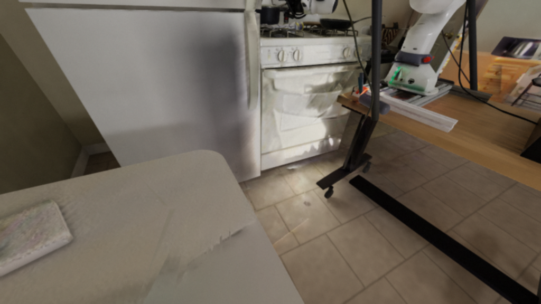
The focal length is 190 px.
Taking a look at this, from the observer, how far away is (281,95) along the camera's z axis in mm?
1115

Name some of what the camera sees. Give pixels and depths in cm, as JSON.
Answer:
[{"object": "whitish rectangular block", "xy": [44, 222], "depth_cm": 31.8}, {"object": "dark grey frying pan", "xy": [341, 23], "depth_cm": 109.7}, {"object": "fridge door", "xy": [206, 56], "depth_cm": 77.4}, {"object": "broiler drawer", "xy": [266, 158], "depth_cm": 137.4}]

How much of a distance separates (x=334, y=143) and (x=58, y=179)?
1.91 meters

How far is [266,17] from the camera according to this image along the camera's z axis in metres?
1.09

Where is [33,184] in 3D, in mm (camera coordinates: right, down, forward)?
(-1209, 166, 967)

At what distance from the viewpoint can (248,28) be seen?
752 millimetres

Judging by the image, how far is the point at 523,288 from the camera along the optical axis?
833 millimetres

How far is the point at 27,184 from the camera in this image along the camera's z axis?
0.93 meters

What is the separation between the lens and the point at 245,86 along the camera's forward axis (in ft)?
3.01

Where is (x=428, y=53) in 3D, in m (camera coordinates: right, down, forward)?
(0.678, -0.422, 0.812)

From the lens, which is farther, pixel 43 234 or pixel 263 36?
pixel 263 36

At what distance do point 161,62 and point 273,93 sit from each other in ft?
1.85

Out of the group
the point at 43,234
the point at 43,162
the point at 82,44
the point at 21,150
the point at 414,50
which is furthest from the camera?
the point at 43,162

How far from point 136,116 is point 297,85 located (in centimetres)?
82.9

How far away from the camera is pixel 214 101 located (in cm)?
89.3

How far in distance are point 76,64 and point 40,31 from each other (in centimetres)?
10.1

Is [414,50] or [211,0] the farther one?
[414,50]

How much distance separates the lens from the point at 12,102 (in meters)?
0.98
